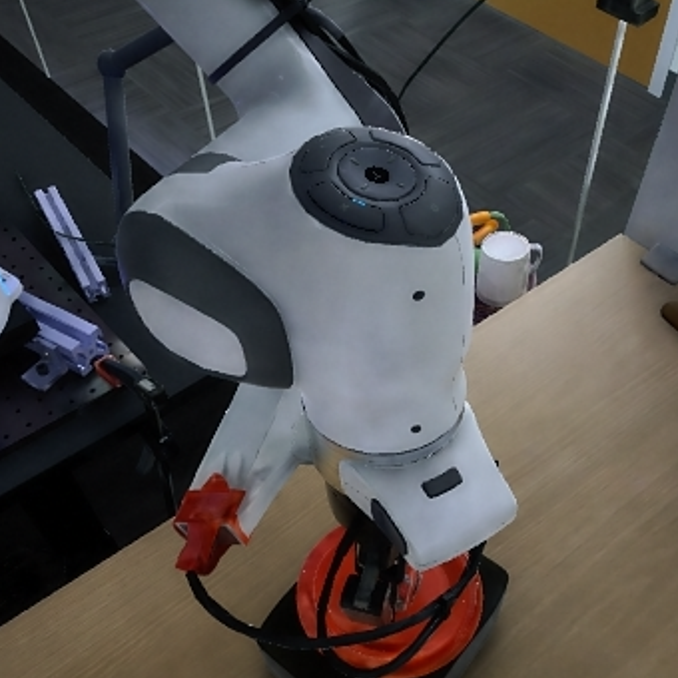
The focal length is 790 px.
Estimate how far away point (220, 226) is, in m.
0.34
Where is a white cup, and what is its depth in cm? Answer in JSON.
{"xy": [497, 274], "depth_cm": 107.7}
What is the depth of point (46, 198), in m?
1.08
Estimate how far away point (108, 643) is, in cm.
67.0
